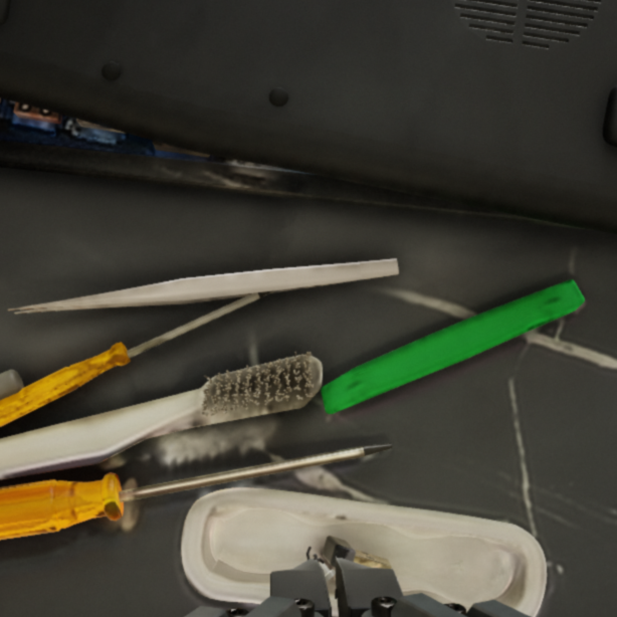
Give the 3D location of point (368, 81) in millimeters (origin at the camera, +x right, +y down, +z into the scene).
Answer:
(17, -66, 234)

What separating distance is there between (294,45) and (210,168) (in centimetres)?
4.5

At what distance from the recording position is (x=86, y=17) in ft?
0.772

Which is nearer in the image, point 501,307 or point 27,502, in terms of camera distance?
point 27,502

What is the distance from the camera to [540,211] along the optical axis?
23.6cm

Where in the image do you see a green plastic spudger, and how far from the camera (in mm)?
[389,372], 250 mm

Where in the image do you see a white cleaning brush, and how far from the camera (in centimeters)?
(114, 436), 24.1 centimeters

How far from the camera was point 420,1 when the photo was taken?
237 millimetres

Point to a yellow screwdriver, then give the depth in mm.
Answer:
(57,497), 230 mm

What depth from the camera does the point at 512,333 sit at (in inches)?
9.97

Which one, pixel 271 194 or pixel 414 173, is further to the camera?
pixel 271 194

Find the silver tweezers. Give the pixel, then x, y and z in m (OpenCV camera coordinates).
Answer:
(190, 292), at (-0.036, -0.005, 0.244)

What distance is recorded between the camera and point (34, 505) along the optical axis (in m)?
0.229

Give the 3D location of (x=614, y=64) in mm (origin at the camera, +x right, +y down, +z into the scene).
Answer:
(89, -71, 236)

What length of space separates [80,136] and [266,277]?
0.235 ft

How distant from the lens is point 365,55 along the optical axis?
0.771 feet

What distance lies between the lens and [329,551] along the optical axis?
10.09 inches

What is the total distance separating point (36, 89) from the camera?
23.5 centimetres

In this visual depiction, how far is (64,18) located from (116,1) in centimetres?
1.6
